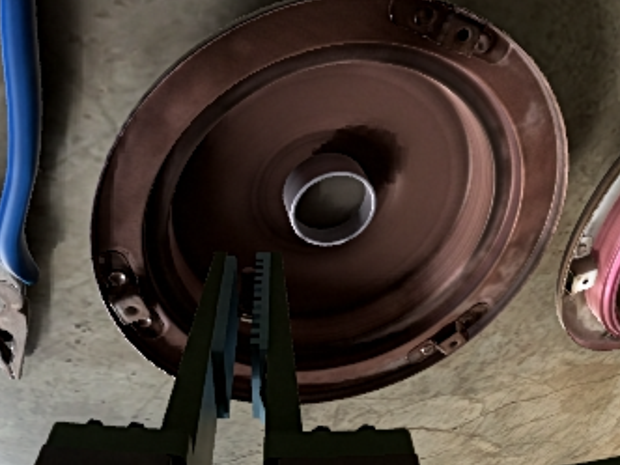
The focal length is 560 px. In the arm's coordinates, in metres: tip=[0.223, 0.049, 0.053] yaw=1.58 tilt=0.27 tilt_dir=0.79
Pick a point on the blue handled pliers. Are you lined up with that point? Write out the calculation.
Blue handled pliers: at (8, 318)
Going straight down, the gripper lands at: (224, 177)
Error right in the picture ~ -0.107 m
Error up in the picture ~ -0.056 m
Picture right, in the arm's axes = (cos(yaw), sin(yaw)) = (cos(1.58), sin(1.58)) = (-0.009, 1.000)
Picture up, in the arm's axes = (-sin(yaw), cos(yaw)) = (-1.000, -0.009)
Move = error right * picture right + error up * picture up = -0.107 * (-0.009, 1.000) + (-0.056) * (-1.000, -0.009) = (0.057, -0.106) m
Target = tip + move = (0.223, 0.049) + (0.057, -0.106) = (0.280, -0.057) m
Distance to move = sqrt(0.057**2 + (-0.106)**2) = 0.120 m
Lined up (within 0.02 m)? 0.120 >= 0.02, so no
